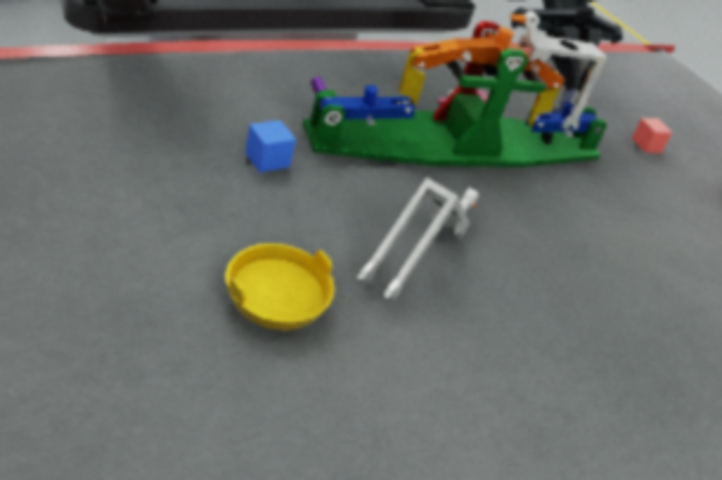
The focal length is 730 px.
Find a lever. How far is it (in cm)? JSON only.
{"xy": [356, 105], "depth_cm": 76.7}
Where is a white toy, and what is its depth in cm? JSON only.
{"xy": [536, 43], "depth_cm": 79.0}
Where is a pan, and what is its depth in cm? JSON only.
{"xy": [273, 292], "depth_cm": 57.4}
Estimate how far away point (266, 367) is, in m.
0.53
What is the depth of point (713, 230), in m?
0.85
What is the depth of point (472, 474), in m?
0.49
